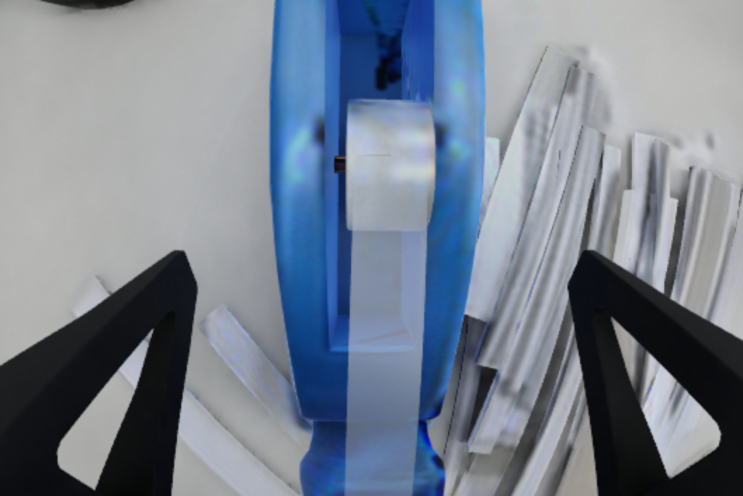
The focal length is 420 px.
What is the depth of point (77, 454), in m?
0.201
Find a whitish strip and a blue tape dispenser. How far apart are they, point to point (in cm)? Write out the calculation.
Whitish strip: pixel (240, 354), depth ~ 19.8 cm
Blue tape dispenser: pixel (378, 69), depth ~ 18.2 cm
Gap in the image plane ~ 15.2 cm
Depth gap = 19.8 - 18.2 = 1.6 cm
Straight-line distance = sqrt(gap in the image plane**2 + depth gap**2) = sqrt(15.2**2 + 1.6**2) = 15.3 cm
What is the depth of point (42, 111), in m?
0.195
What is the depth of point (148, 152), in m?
0.197
